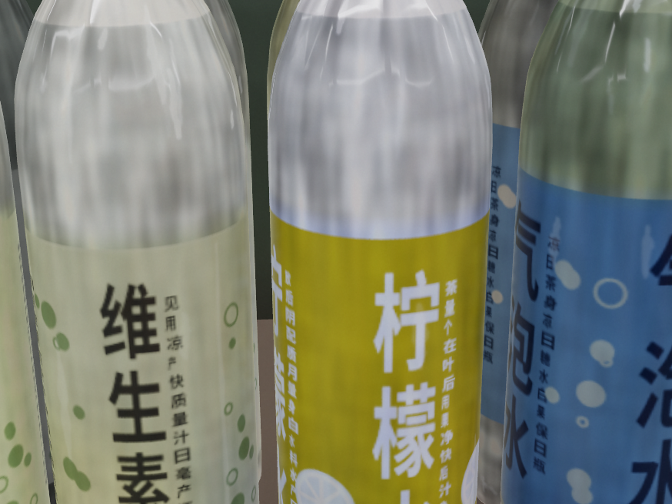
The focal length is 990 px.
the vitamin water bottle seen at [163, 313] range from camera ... 25.4 cm
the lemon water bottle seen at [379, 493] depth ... 27.9 cm
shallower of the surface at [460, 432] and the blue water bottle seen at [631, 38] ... The blue water bottle seen at [631, 38]
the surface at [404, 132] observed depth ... 24.3 cm
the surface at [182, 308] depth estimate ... 25.6 cm
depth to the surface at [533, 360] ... 28.2 cm
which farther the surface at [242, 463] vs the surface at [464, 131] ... The surface at [242, 463]
